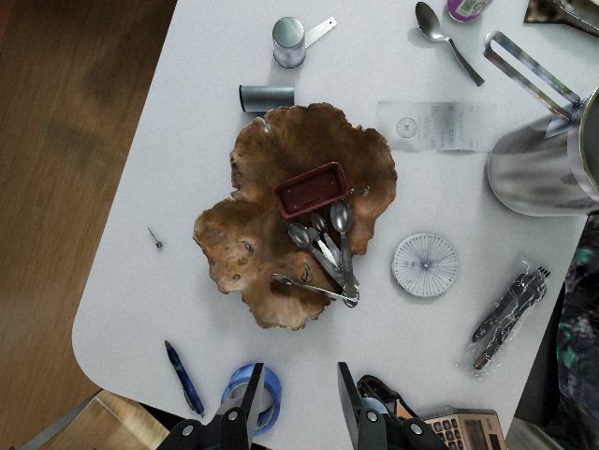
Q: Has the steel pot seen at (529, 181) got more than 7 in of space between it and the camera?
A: yes
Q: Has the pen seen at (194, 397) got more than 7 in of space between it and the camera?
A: yes
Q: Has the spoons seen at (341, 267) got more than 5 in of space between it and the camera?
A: yes
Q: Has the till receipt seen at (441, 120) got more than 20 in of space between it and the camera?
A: no
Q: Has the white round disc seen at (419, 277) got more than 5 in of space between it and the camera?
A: yes
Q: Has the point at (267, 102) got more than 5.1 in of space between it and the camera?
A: yes
